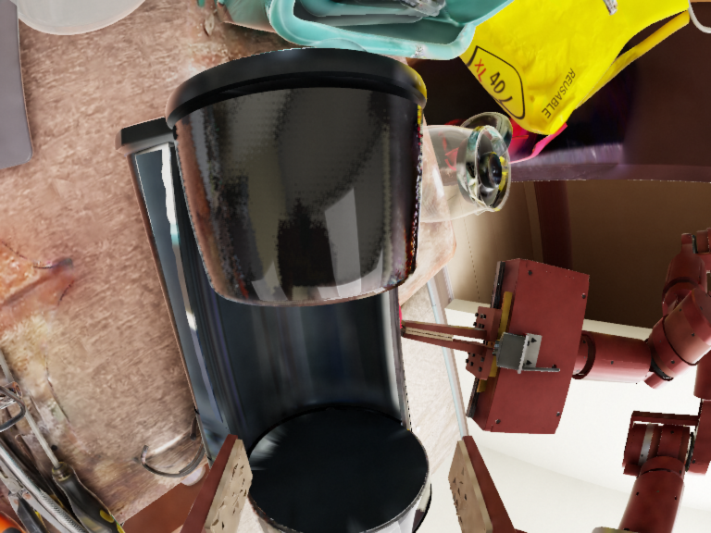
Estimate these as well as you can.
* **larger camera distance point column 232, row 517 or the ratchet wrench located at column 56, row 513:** The ratchet wrench located at column 56, row 513.
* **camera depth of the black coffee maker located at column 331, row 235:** 123 millimetres.
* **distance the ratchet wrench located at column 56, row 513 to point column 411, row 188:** 368 millimetres.
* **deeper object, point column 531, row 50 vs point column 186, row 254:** Point column 531, row 50.
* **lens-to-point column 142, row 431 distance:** 249 millimetres.
